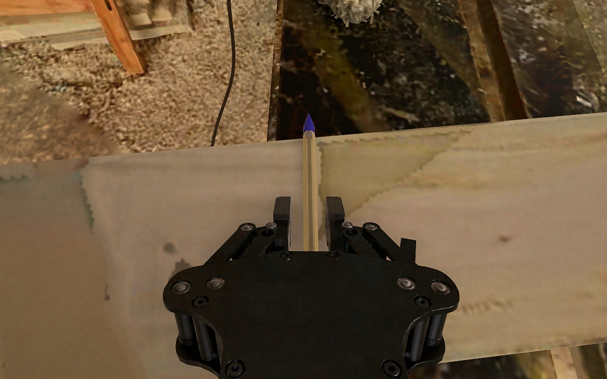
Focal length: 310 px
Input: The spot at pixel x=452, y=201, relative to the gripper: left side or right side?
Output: right
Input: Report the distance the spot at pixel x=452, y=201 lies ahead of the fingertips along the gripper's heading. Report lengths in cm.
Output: 1.7 centimetres
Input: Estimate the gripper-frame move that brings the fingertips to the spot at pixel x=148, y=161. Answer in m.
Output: left by 0.095 metres; up by 0.015 metres; forward by 0.034 metres
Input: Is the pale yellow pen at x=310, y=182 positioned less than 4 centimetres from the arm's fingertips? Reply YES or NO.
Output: YES
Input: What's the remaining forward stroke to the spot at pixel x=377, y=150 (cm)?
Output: 4.1 centimetres
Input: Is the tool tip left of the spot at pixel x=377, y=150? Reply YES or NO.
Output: YES
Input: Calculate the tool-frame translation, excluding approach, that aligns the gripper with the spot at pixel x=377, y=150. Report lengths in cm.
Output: right by 4.2 centimetres; up by 2.1 centimetres
